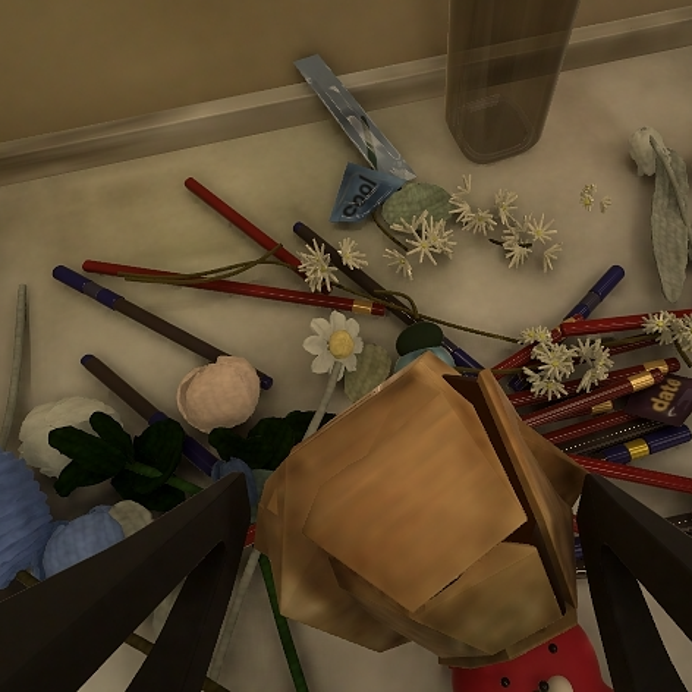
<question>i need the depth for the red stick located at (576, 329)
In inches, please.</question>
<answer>The depth is 9.9 in.</answer>
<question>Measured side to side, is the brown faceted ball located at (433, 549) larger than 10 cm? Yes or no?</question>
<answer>No</answer>
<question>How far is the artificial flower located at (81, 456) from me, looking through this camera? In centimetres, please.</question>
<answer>Looks like 22.0 cm.</answer>
